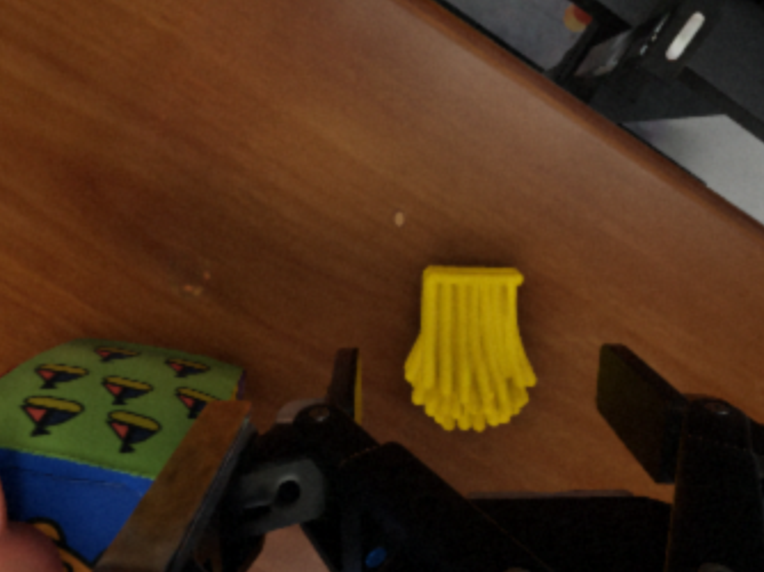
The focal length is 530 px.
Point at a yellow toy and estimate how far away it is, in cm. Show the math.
Pixel: (476, 380)
Endpoints: (469, 427), (474, 268)
Size in pixels = √((474 - 469)² + (427 - 268)²) = 159 px
True size ≈ 6.6 cm
Distance = focal length × true size / size in pixels = 530 × 6.6 / 159 = 22.0 cm
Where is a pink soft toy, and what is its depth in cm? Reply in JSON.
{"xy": [3, 570], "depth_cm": 13.2}
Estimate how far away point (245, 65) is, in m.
0.202
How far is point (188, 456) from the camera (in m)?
0.093
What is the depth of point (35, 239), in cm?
21.6
